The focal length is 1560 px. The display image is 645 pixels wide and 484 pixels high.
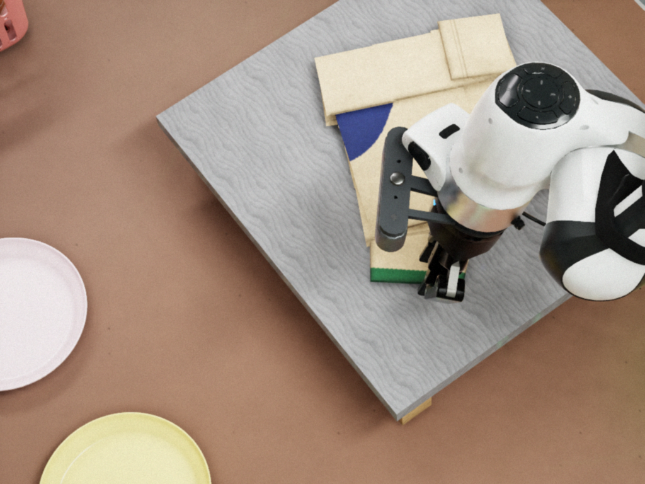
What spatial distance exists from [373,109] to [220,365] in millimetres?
331

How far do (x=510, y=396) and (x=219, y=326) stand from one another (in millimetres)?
335

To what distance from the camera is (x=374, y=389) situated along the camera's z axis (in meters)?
1.604

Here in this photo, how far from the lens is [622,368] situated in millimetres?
1706

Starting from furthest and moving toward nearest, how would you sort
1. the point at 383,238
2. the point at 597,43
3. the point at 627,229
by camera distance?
the point at 597,43, the point at 383,238, the point at 627,229

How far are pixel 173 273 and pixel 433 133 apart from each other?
45.6 cm

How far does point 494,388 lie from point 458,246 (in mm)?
271

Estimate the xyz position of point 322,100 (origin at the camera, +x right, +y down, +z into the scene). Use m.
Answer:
(0.000, -0.160, 1.762)

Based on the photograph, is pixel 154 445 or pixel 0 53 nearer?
pixel 154 445

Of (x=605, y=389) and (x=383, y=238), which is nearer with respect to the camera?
(x=383, y=238)

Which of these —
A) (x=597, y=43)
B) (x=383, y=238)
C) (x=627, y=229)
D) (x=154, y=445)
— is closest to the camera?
(x=627, y=229)

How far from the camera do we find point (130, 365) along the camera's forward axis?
5.724 feet

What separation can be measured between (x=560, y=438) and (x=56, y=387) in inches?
21.99

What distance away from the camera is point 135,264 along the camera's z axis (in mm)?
1803

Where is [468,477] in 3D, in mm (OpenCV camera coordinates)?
(156, 251, 1661)

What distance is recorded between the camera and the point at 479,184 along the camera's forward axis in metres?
1.392

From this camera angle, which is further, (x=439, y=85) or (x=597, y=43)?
(x=597, y=43)

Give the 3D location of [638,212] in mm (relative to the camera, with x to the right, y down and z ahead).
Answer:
(256, -24, 1263)

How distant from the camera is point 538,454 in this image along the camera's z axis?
166.8 cm

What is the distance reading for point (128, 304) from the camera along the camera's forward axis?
5.839 feet

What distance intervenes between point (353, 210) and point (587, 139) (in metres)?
0.408

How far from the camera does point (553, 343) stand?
1.725 metres

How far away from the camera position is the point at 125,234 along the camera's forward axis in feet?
5.976
